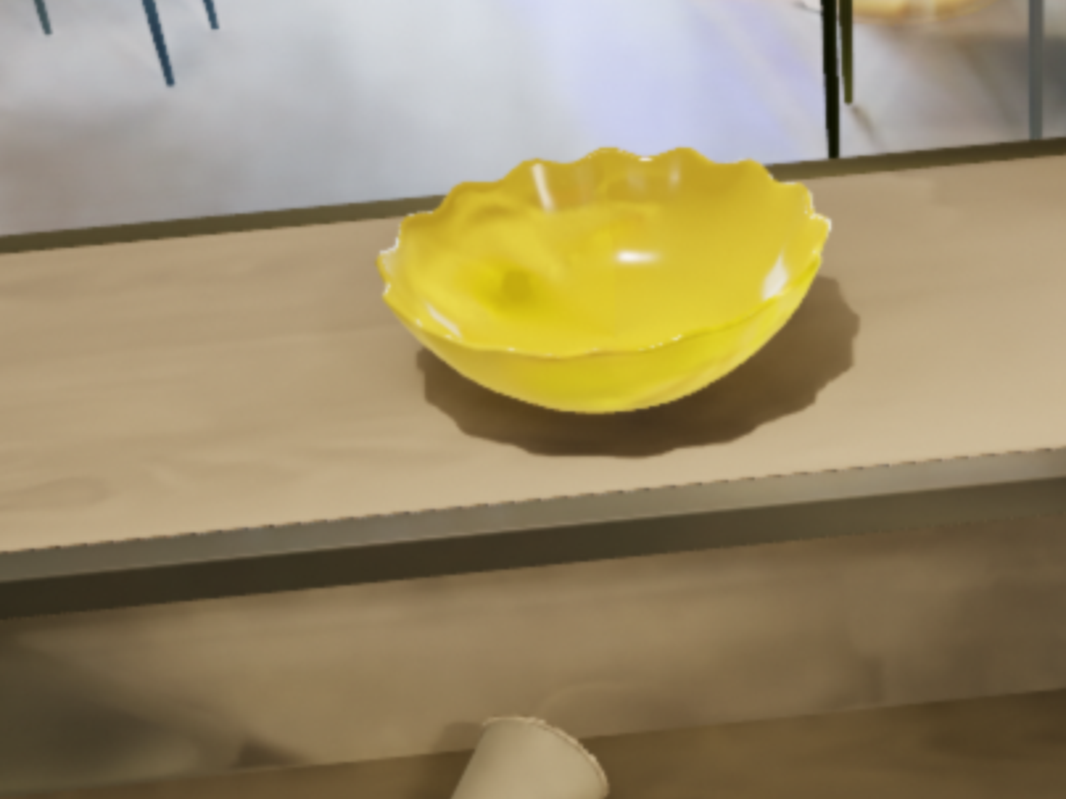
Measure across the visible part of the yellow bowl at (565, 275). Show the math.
Physical size ≈ 18.6 cm
Edges: (383, 279), (812, 279)
Apparent size = 812 − 383 = 429 px
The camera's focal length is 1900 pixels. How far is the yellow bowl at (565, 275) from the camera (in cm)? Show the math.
Distance = focal length × physical size / apparent size = 1900 × 18.6 / 429 = 82.4 cm
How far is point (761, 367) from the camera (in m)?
0.817
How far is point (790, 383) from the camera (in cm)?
80.5
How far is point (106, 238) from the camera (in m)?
0.961
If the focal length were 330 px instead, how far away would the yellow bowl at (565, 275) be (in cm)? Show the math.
Distance = focal length × physical size / apparent size = 330 × 18.6 / 429 = 14.3 cm
